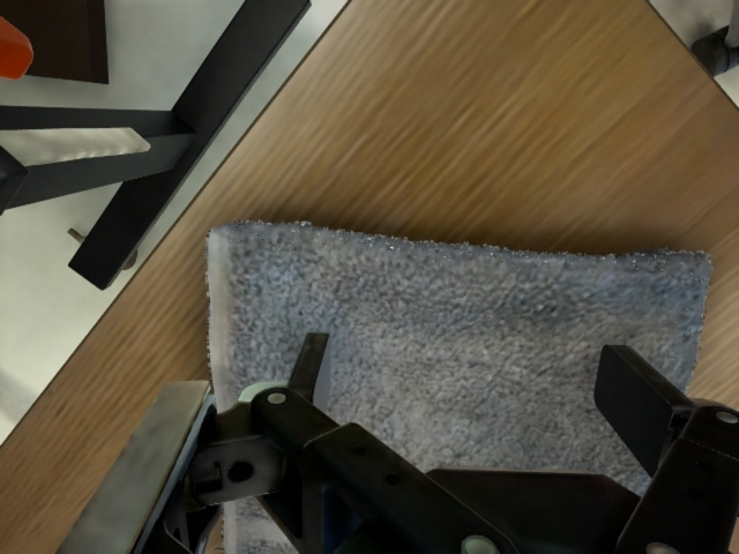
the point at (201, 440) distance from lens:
0.098 m
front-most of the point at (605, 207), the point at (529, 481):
The point at (529, 481)
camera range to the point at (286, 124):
0.166 m
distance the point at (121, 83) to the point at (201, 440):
0.907 m
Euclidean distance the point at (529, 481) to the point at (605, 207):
0.117 m
